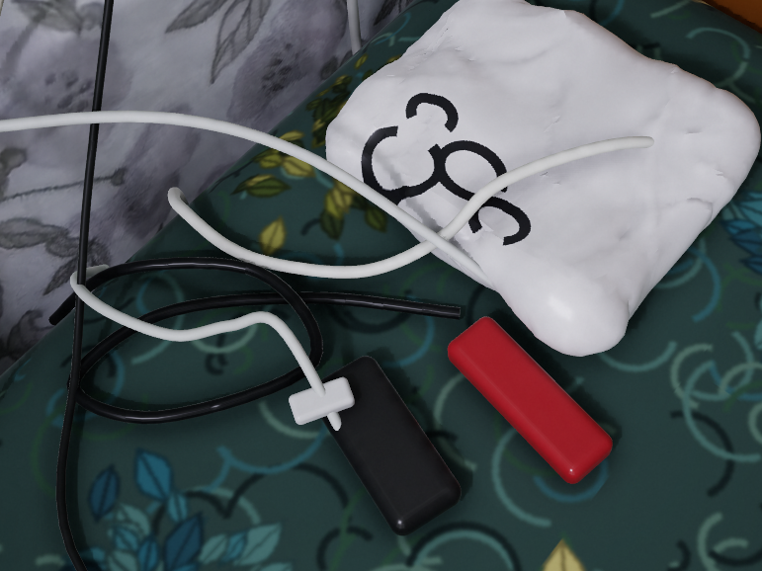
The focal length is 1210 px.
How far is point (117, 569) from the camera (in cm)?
41.5
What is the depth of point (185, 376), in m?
0.454
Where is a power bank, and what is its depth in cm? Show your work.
Pixel: (370, 424)
Edges: (337, 370), (433, 519)
Size in the image = √((433 − 337)² + (519 − 370)²) = 177 px
Real size ≈ 6.5 cm
Distance = focal length × real size ÷ size in the image = 1210 × 6.5 ÷ 177 = 44.4 cm
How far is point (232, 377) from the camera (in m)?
0.454
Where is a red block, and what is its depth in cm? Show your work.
Pixel: (549, 412)
Edges: (464, 331), (595, 467)
Size in the image = √((595 − 464)² + (467 − 331)²) = 189 px
Real size ≈ 7.0 cm
Distance = focal length × real size ÷ size in the image = 1210 × 7.0 ÷ 189 = 44.8 cm
